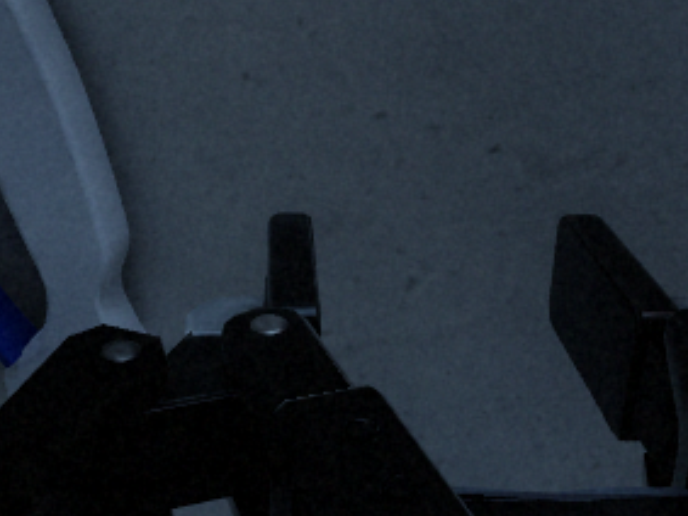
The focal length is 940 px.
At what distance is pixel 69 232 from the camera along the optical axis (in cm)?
25.9

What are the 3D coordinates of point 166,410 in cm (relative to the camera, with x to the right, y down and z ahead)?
(-2.1, 1.8, 11.3)

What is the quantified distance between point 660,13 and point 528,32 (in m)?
0.030

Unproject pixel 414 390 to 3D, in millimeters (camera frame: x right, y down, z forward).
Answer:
(20, 38, 280)

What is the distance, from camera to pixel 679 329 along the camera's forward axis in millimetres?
126

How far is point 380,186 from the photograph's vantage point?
25.5 centimetres

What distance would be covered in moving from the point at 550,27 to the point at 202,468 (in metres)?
0.153

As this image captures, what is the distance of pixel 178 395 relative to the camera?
0.116 meters

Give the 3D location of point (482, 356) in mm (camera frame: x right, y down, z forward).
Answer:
(39, 27, 271)

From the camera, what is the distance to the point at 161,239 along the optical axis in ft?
0.905

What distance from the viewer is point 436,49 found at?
23.6cm

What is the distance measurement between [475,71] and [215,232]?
8.8cm

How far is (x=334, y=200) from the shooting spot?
0.851ft

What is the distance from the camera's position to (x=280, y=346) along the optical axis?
0.382 feet

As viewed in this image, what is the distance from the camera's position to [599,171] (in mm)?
241
